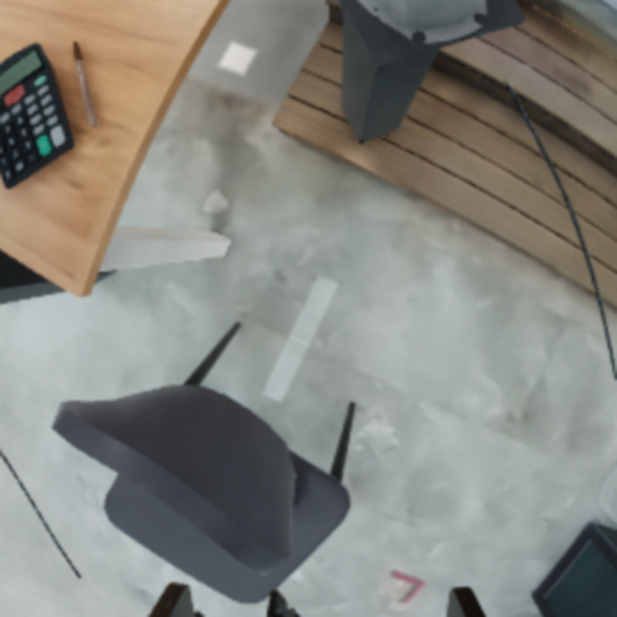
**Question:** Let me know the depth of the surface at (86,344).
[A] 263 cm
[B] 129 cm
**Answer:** B

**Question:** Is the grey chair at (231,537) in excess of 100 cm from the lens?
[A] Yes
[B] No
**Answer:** B

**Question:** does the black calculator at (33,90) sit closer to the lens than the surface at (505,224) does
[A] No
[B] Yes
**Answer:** B

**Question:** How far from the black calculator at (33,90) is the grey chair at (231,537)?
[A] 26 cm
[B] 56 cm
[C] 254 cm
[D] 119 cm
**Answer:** B

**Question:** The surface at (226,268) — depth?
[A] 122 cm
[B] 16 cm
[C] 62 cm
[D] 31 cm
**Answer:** A

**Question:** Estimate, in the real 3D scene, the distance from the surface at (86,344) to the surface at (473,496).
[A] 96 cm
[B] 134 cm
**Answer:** B

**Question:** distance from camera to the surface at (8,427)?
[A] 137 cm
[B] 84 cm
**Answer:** A

